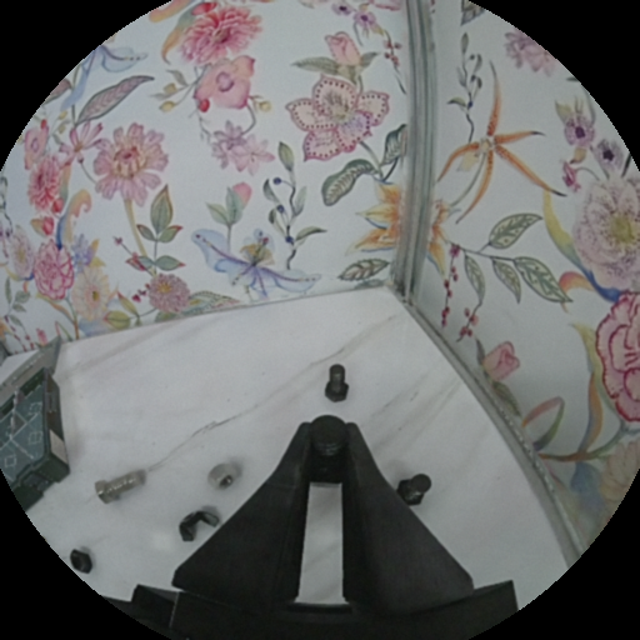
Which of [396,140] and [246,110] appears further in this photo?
[396,140]

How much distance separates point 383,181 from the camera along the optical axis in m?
0.358

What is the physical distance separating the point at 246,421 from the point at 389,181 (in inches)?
16.28

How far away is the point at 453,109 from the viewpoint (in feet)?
0.732

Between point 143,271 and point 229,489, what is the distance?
15.42 inches

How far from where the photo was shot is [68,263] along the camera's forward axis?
0.947 feet

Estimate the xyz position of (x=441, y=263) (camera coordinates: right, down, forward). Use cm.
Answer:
(20.6, -9.6, 36.8)

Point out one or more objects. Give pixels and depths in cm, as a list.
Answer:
- silver nut [219,474]: 15.6 cm
- black screw [334,436]: 8.0 cm
- black wing nut [210,518]: 13.6 cm
- silver screw [103,489]: 12.1 cm

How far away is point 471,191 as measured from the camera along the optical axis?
0.260 m

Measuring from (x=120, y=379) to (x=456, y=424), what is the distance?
43.2 centimetres

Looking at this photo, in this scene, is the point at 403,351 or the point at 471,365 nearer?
the point at 403,351

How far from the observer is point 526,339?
219 mm

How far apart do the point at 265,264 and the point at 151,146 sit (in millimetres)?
293

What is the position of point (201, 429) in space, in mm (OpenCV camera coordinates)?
(-122, 113, 213)

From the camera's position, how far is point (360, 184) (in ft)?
1.177

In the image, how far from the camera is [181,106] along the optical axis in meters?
0.221

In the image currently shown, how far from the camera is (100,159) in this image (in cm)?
21.9
